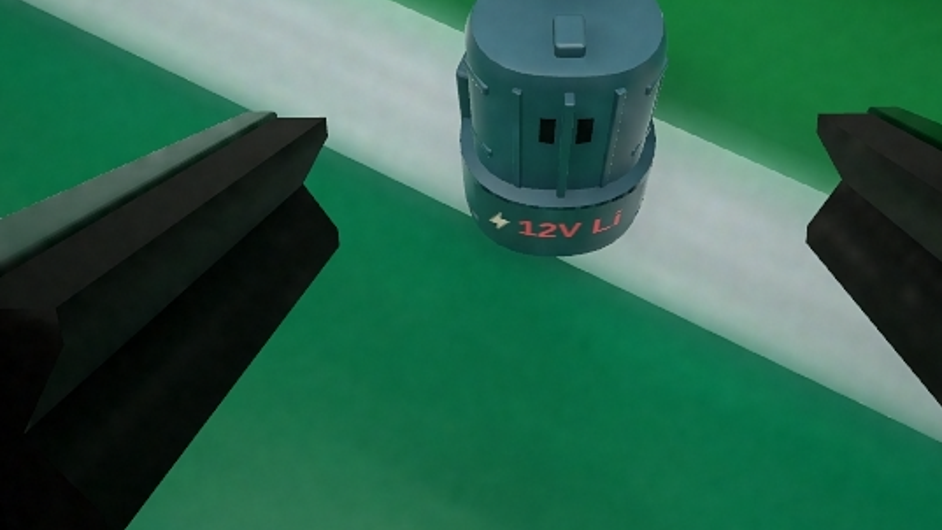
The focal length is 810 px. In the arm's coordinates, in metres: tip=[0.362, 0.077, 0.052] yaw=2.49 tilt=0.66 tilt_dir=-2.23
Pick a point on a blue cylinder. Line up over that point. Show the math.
Blue cylinder: pixel (532, 169)
Spot straight below the gripper: (568, 286)
Gap right in the image ≈ -0.008 m
Gap up in the image ≈ 0.013 m
Image right, in the arm's axes = (cos(yaw), sin(yaw)) = (cos(2.49), sin(2.49)) = (-0.795, 0.606)
Image up, in the arm's axes = (-sin(yaw), cos(yaw)) = (-0.606, -0.795)
Move = gap right × image right + gap up × image up = -0.008 × (-0.795, 0.606) + 0.013 × (-0.606, -0.795) = (-0.002, -0.015) m
Target = tip + move = (0.362, 0.077) + (-0.002, -0.015) = (0.360, 0.062) m
Length of the move = √((-0.002)² + (-0.015)²) = 0.015 m
Already lined up (within 0.02 m)? 0.015 < 0.02, so yes
